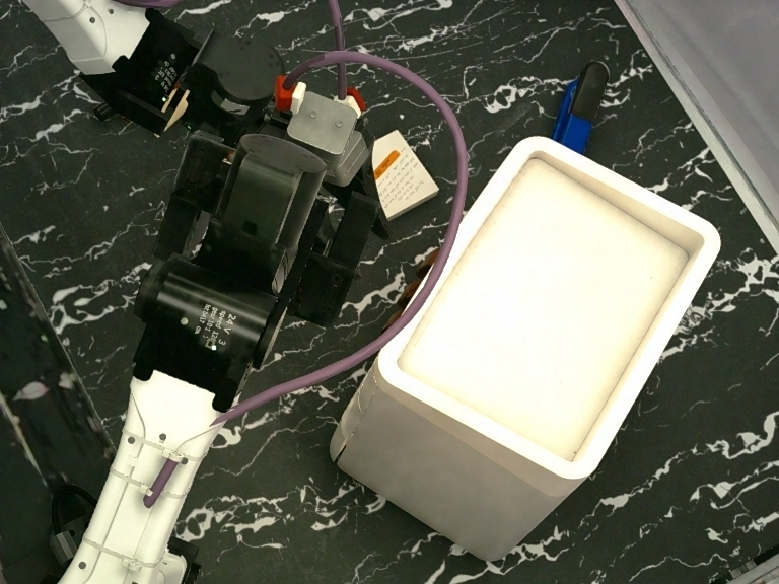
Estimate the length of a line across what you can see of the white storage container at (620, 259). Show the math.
Real size ~ 36.8 cm
Opposite edges: (419, 519), (631, 181)
Apparent size = sqrt((631 - 419)**2 + (519 - 181)**2) = 399 px
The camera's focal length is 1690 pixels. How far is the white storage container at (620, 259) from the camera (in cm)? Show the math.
Distance = focal length * real size / apparent size = 1690 * 36.8 / 399 = 155.9 cm
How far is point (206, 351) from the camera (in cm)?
102.1
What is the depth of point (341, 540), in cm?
156.3
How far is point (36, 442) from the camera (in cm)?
154.2
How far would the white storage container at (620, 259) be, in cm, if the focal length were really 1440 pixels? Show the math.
Distance = focal length * real size / apparent size = 1440 * 36.8 / 399 = 132.8 cm
